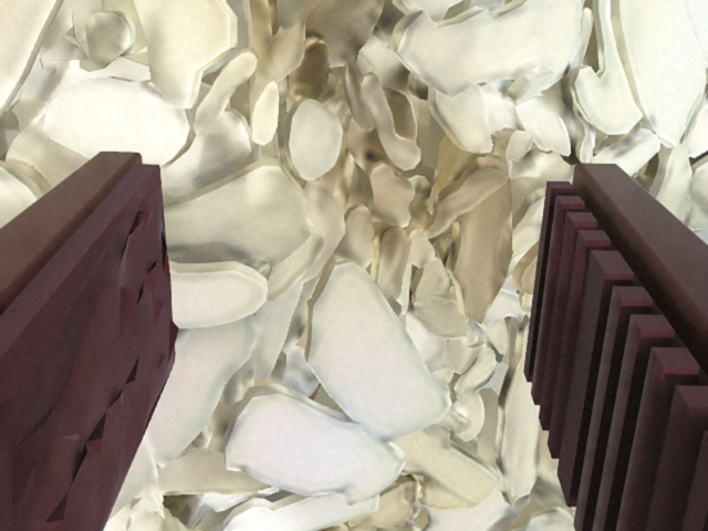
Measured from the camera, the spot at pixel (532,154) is 0.18 metres away.
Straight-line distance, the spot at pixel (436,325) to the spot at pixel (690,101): 0.07 metres.
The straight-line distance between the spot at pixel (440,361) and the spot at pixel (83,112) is 0.12 metres.
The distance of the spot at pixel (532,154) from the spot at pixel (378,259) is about 0.05 metres.
